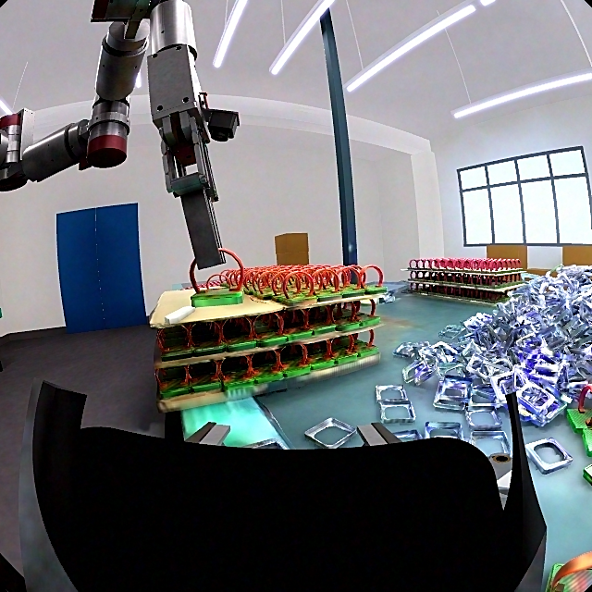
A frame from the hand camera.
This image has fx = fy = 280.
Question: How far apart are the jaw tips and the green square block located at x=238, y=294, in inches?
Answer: The fingertips are 5.3in from the green square block located at x=238, y=294.

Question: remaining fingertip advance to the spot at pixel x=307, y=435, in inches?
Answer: About 6.1in, forward only.

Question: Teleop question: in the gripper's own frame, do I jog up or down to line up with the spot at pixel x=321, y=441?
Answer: In the tool frame, the vertical direction toward the spot at pixel x=321, y=441 is down.

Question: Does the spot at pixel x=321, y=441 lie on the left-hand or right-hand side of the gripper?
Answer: right

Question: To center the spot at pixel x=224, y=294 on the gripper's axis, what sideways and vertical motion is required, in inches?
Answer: The alignment correction needed for the spot at pixel x=224, y=294 in the gripper frame is 2.3in left and 3.4in up.

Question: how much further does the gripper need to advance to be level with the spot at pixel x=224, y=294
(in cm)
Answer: Still 8.8cm.

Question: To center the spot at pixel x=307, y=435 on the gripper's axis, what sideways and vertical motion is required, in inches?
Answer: The in-plane displacement from the gripper axis to the spot at pixel x=307, y=435 amounts to 0.5in right and 2.2in down.

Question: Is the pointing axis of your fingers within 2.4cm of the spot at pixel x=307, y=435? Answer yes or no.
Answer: No

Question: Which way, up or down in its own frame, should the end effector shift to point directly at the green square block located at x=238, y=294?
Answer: In the end effector's frame, the vertical direction toward the green square block located at x=238, y=294 is up.

